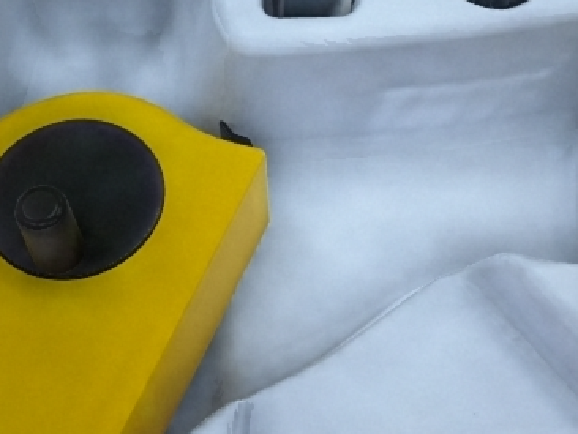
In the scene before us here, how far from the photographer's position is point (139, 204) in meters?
0.17

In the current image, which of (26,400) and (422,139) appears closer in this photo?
(26,400)

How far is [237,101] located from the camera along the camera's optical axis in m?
0.19

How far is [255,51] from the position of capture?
183 millimetres

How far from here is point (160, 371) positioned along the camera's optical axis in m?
0.16

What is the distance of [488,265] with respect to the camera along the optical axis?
17.1cm

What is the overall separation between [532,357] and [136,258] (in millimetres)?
62

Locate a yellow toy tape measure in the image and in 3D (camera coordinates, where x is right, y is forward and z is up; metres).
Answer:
[32,366], at (-0.038, 0.160, -0.023)

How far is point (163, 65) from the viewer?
8.50 inches

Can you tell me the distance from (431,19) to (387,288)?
0.153 ft

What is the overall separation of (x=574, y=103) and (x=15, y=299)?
4.32 inches

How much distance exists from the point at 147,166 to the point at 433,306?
51 mm

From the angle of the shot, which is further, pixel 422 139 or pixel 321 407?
pixel 422 139

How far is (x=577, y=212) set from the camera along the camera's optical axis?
0.674ft

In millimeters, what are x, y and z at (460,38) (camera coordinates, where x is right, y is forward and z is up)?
(29, 189, 31)

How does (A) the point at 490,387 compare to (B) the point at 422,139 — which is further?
(B) the point at 422,139

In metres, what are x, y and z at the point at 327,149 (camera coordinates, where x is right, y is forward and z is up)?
(0.007, 0.201, 0.013)

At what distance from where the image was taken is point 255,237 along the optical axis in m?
0.19
